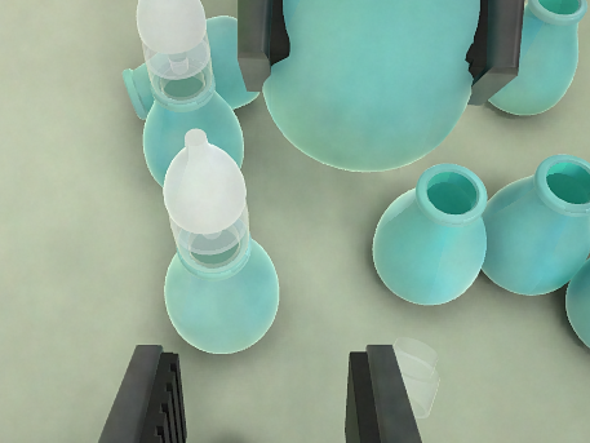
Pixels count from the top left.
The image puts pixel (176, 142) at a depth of 8.4 in.
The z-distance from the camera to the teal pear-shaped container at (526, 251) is 8.0 in.
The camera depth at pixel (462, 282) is 8.1 in.
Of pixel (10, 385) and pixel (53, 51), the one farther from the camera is pixel (53, 51).
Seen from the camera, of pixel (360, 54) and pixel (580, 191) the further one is pixel (580, 191).
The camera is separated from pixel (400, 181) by 9.9 in.
